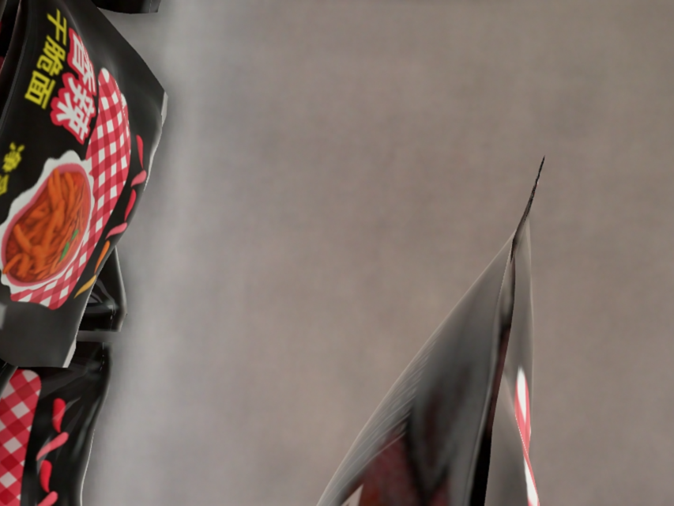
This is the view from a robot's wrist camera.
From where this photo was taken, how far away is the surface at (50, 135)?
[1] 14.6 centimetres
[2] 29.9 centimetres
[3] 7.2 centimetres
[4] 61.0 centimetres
2
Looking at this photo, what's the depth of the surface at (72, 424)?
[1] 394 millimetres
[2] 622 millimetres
1
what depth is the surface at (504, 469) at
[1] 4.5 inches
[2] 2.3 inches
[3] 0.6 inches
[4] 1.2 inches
1
